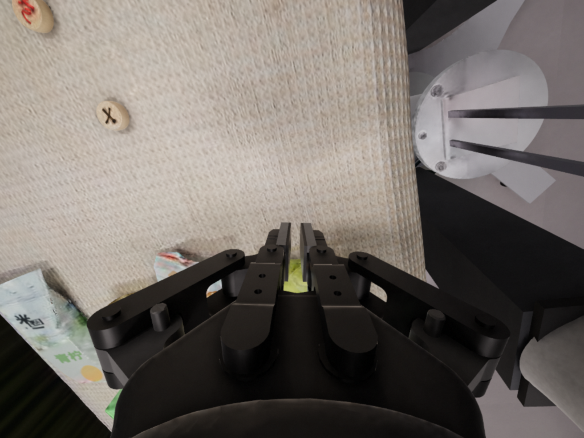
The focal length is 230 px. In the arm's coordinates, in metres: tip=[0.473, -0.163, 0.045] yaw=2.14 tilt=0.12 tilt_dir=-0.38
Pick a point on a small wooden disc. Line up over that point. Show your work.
Small wooden disc: at (27, 11)
Spot straight below the gripper: (304, 196)
Offset right in the image ≈ -0.228 m
Offset up in the image ≈ 0.147 m
Image right, in the arm's axes = (cos(yaw), sin(yaw)) = (cos(2.14), sin(2.14)) = (-0.539, 0.842)
Image up, in the arm's axes = (-sin(yaw), cos(yaw)) = (-0.842, -0.539)
Move = offset right × image right + offset up × image up = -0.228 × (-0.539, 0.842) + 0.147 × (-0.842, -0.539) = (-0.001, -0.271) m
Target = tip + move = (0.473, -0.163) + (-0.001, -0.271) = (0.472, -0.434) m
Distance to move = √((-0.001)² + (-0.271)²) = 0.271 m
Already lined up (within 0.02 m)? 0.271 ≥ 0.02, so no
